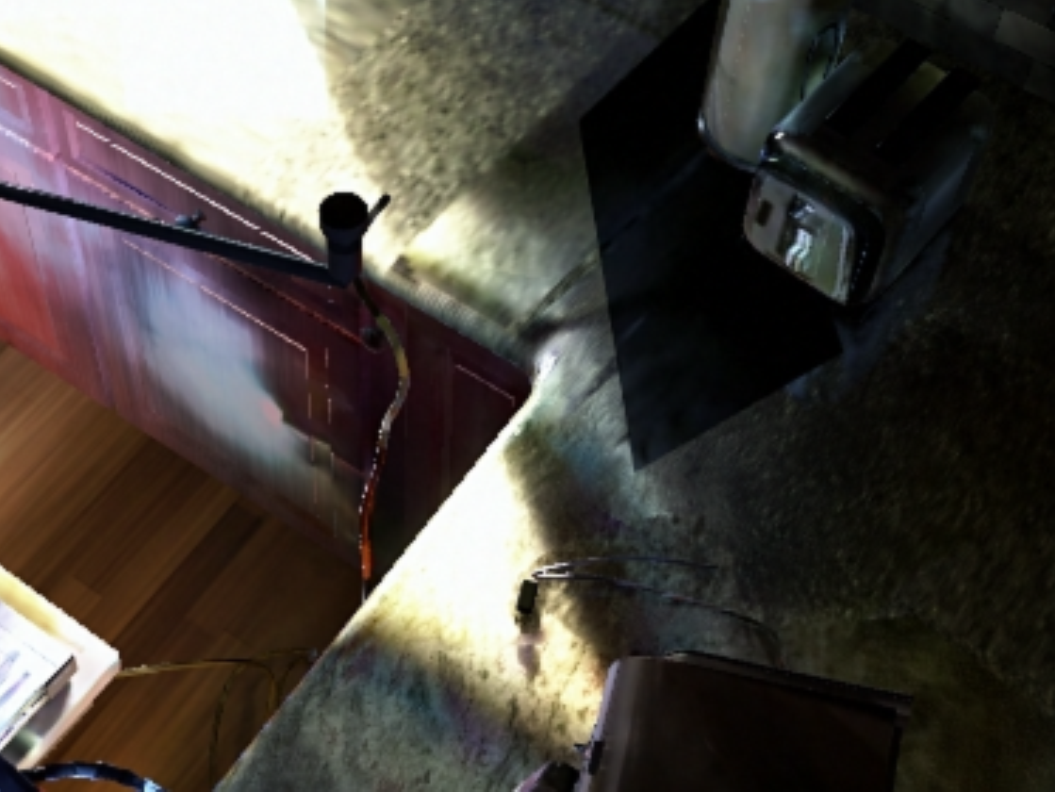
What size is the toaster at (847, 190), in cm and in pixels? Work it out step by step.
Actual size ~ 26.6 cm
Opposite edges: (776, 271), (958, 68)
Size in pixels = sqrt((958 - 776)**2 + (271 - 68)**2) = 273 px
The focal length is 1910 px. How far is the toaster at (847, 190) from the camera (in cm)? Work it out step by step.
Depth = focal length * actual size / size in pixels = 1910 * 26.6 / 273 = 186.1 cm
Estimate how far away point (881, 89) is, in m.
1.860
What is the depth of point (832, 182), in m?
1.807
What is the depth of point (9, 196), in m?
1.647
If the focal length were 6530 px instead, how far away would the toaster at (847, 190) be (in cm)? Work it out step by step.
Depth = focal length * actual size / size in pixels = 6530 * 26.6 / 273 = 636.3 cm
